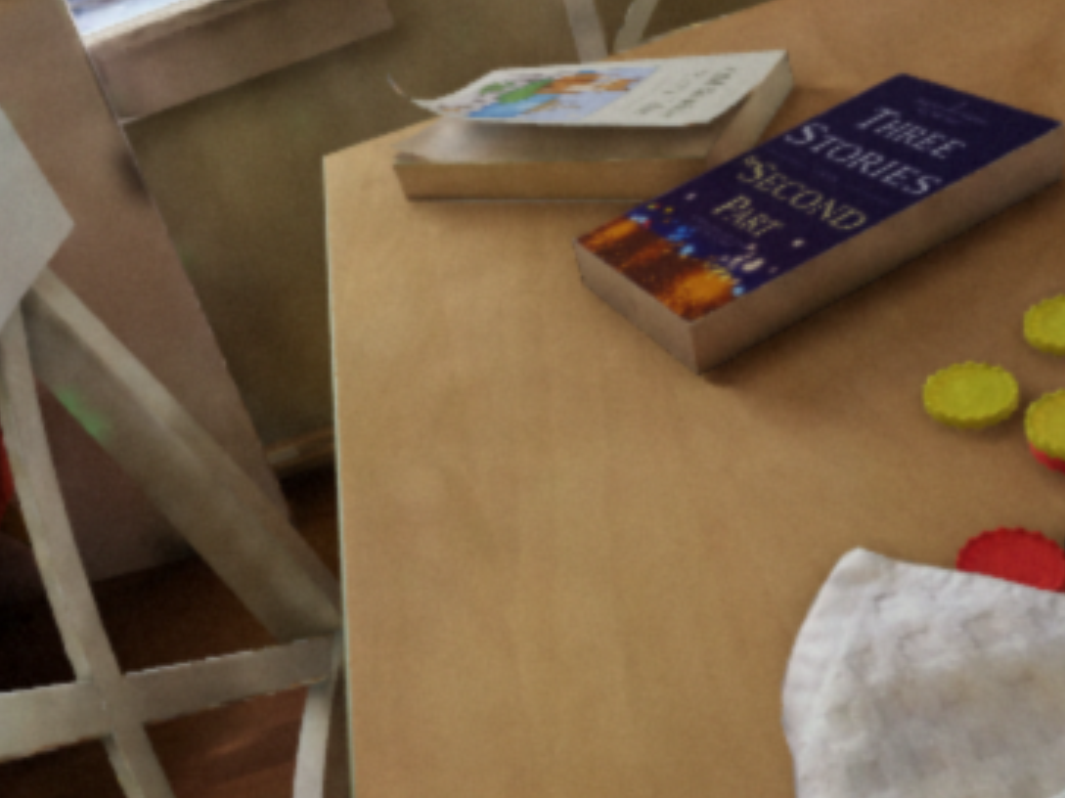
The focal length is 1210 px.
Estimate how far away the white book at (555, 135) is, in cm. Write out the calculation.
Physical span ≈ 21.0 cm
Opposite edges: (393, 147), (767, 121)
Span in pixels = sqrt((767 - 393)^2 + (147 - 121)^2) = 375 px
Depth = focal length * physical span / span in pixels = 1210 * 21.0 / 375 = 67.8 cm
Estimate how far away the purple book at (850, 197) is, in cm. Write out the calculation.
Physical span ≈ 19.8 cm
Opposite edges: (622, 314), (1023, 109)
Span in pixels = sqrt((1023 - 622)^2 + (314 - 109)^2) = 450 px
Depth = focal length * physical span / span in pixels = 1210 * 19.8 / 450 = 53.2 cm
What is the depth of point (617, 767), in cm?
35.9
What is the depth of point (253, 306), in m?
1.711
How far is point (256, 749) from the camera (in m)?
1.404
